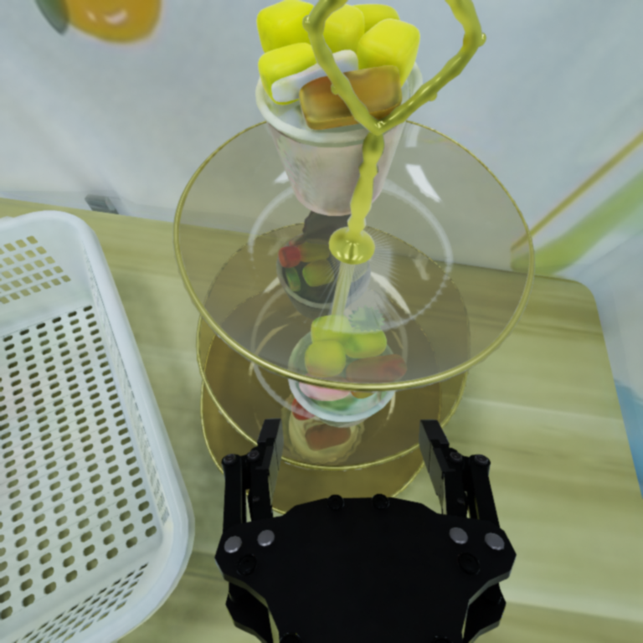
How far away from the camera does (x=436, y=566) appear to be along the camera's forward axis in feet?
0.32

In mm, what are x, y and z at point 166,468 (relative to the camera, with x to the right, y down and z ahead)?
(-103, 98, 224)

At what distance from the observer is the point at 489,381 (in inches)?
14.68

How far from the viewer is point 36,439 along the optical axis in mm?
315

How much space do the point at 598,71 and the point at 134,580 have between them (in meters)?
0.46

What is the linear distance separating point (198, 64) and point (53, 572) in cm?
41.5

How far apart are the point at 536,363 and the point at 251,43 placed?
0.41 meters

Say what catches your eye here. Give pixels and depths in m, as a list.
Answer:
- white plastic basket [125, 359]: 0.257 m

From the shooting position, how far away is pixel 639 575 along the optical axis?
29.8 cm

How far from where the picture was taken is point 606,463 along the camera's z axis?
0.34 meters

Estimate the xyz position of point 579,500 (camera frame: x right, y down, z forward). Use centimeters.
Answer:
(24.7, 17.1, 32.3)

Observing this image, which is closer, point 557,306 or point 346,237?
point 346,237

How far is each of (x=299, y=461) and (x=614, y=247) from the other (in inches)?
17.86

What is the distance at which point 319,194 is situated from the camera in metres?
0.16

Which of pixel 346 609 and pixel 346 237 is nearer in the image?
pixel 346 609

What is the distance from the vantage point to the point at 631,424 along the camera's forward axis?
1.219ft

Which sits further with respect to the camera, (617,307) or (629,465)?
(617,307)

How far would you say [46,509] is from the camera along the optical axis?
289 mm
